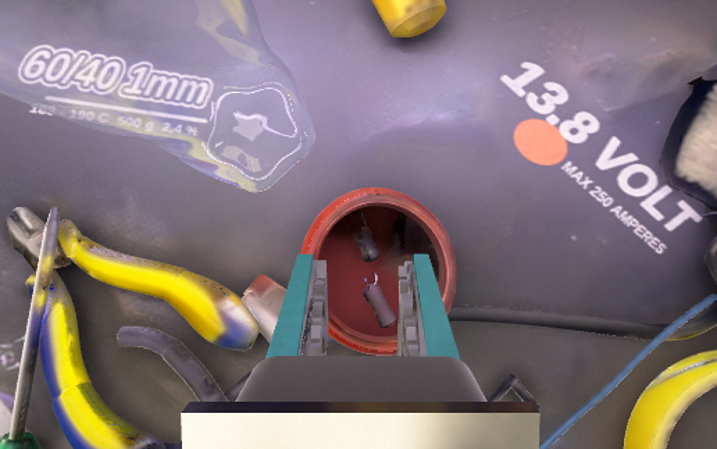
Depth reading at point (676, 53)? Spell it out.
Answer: nine inches
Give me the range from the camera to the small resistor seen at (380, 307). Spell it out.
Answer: eight inches
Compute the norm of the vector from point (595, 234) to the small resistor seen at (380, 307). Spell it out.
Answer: four inches
